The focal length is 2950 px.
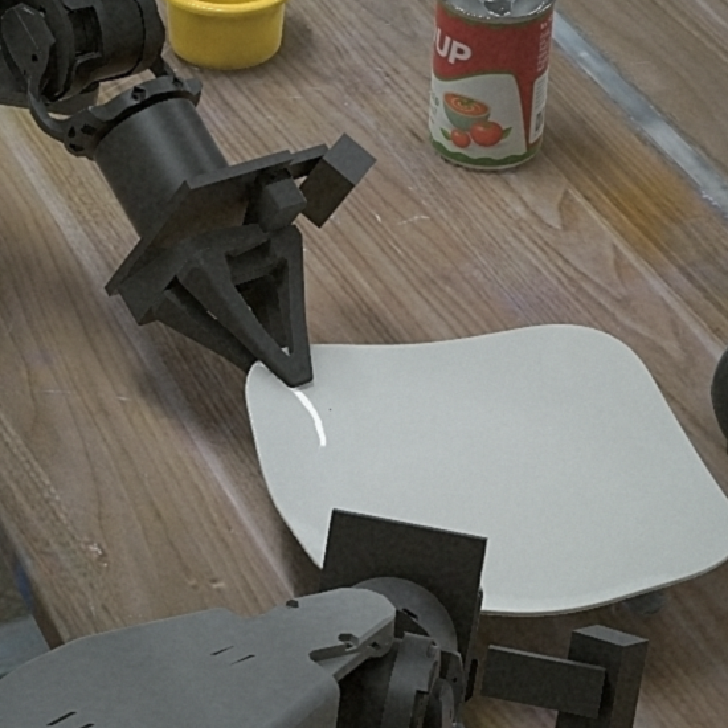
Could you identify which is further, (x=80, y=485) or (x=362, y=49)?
(x=362, y=49)

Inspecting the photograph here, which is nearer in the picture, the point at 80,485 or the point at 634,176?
the point at 80,485

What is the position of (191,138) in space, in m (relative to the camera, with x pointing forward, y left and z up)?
(1.454, 0.085, 0.111)

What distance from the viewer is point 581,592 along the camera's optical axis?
1.340 m

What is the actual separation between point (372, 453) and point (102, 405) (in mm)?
159

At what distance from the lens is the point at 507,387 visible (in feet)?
4.831

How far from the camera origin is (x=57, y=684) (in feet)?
3.319

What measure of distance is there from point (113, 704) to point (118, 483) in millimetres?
452

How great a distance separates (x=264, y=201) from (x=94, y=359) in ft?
0.485

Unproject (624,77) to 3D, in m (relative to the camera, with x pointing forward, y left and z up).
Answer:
(1.773, -0.156, 0.172)

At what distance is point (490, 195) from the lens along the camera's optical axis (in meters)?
1.666

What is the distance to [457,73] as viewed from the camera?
165.2cm

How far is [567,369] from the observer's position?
147.8 centimetres

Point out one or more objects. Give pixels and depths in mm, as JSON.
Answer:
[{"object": "white plate", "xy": [600, 429], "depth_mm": 1451}]

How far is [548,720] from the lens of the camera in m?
1.330

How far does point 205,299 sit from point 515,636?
0.732ft

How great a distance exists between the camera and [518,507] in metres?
1.398

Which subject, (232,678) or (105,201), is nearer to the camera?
(232,678)
